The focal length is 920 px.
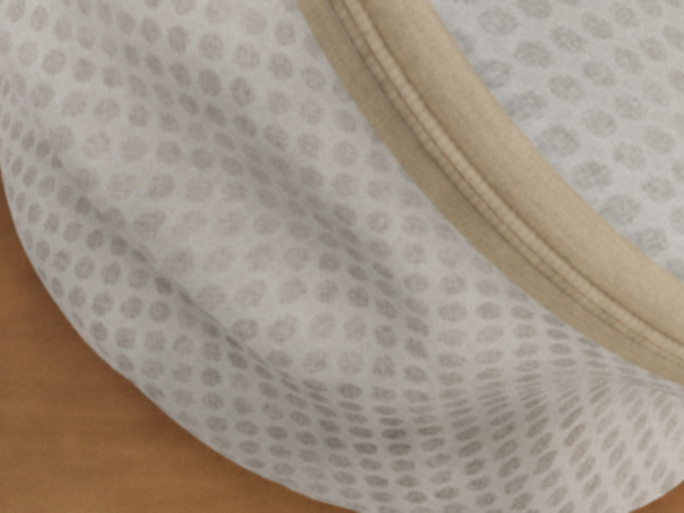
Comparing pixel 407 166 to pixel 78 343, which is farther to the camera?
pixel 78 343

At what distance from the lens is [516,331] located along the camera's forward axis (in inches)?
4.32

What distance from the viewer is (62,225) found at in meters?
0.15

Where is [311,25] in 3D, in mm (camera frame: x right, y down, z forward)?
(-3, -25, 98)

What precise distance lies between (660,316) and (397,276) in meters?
0.03

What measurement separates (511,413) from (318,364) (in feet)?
0.10

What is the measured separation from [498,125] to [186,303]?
61 millimetres

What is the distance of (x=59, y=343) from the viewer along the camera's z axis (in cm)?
19.4

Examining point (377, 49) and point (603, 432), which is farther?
point (603, 432)

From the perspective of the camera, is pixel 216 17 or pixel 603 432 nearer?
pixel 216 17

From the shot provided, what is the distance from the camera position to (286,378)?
129 millimetres

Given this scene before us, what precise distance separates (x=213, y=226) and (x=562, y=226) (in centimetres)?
4.8

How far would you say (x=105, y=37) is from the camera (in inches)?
4.63

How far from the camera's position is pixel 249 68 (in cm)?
10.3

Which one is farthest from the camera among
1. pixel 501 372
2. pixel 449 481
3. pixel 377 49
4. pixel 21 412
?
pixel 21 412

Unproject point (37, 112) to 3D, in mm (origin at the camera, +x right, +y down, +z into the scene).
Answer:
(-42, -20, 128)

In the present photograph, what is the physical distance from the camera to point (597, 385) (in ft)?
0.43

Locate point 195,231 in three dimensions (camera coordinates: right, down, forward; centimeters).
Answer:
(-1.9, -0.3, 12.2)

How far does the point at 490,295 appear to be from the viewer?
10.7 centimetres

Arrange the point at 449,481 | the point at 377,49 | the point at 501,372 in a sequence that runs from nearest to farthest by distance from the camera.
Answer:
the point at 377,49
the point at 501,372
the point at 449,481

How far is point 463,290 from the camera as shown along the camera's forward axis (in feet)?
0.35

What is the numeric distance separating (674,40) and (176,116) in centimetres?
6.1

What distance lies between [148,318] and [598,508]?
0.252ft
